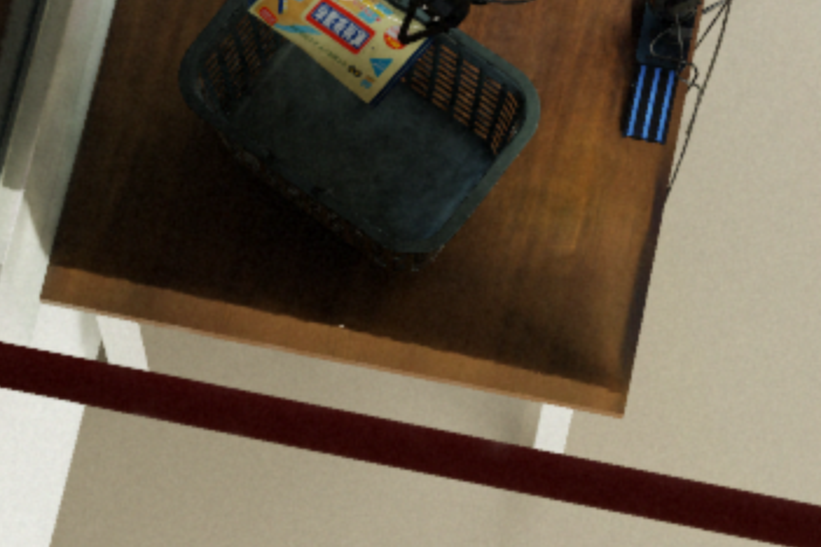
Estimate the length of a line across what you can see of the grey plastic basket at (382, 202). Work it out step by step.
Actual span ≈ 43.5 cm
Edge pixels: (225, 2), (486, 194)
Span in the image = √((486 - 225)² + (194 - 2)²) = 324 px
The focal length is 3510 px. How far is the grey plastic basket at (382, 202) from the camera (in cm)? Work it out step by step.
Distance = focal length × actual span / span in the image = 3510 × 43.5 / 324 = 471.2 cm
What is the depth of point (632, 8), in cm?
493.6
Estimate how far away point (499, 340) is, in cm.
478.8
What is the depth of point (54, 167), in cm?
474.7
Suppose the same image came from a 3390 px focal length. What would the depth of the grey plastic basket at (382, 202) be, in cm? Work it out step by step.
Distance = focal length × actual span / span in the image = 3390 × 43.5 / 324 = 455.1 cm
